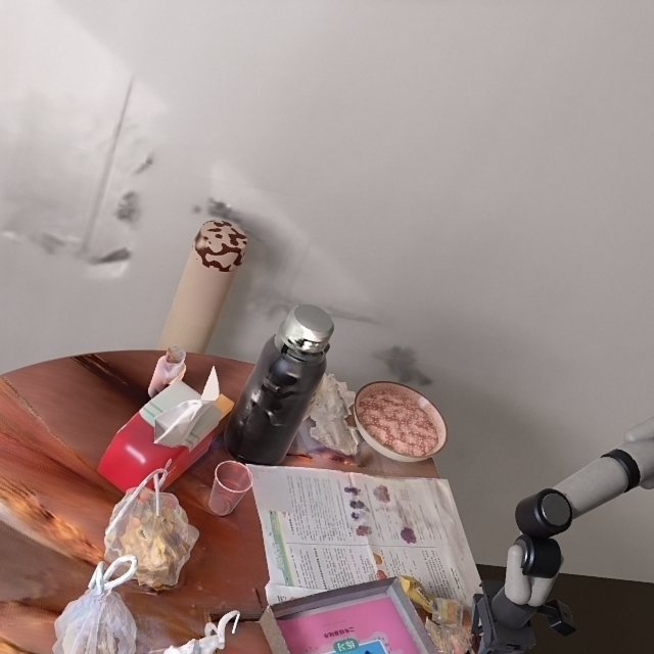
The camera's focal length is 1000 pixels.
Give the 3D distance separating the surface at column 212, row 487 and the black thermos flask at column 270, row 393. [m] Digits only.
0.19

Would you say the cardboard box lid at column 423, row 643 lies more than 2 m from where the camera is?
No.

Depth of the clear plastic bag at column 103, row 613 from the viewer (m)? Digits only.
1.25

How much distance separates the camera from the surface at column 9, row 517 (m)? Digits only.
1.43

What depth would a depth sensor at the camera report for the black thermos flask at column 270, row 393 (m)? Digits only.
1.55

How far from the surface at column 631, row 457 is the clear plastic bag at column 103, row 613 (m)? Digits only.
0.79

